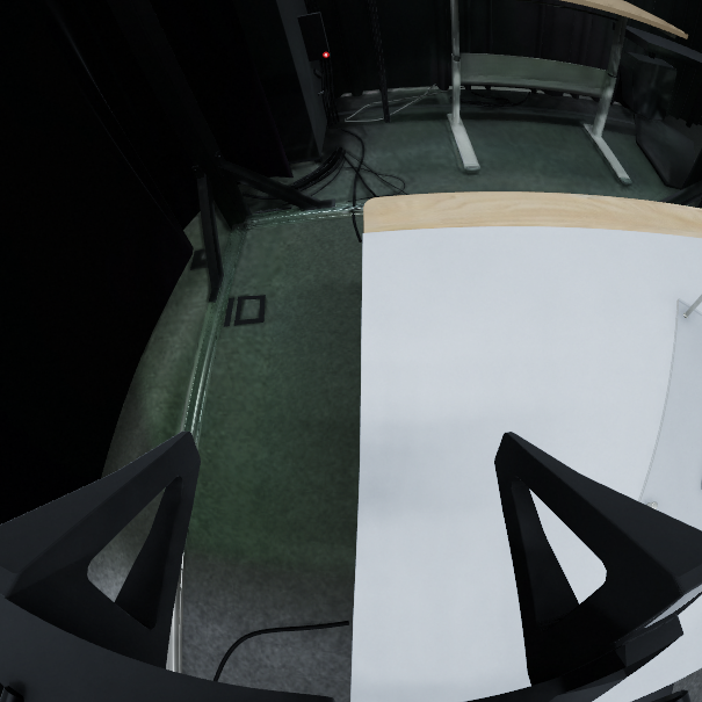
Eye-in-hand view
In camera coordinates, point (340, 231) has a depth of 121 centimeters.
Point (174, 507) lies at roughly 9 centimeters from the camera.
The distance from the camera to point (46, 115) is 45 centimeters.
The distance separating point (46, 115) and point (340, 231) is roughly 98 centimeters.
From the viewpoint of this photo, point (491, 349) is 31 centimeters away.
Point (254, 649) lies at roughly 67 centimeters from the camera.
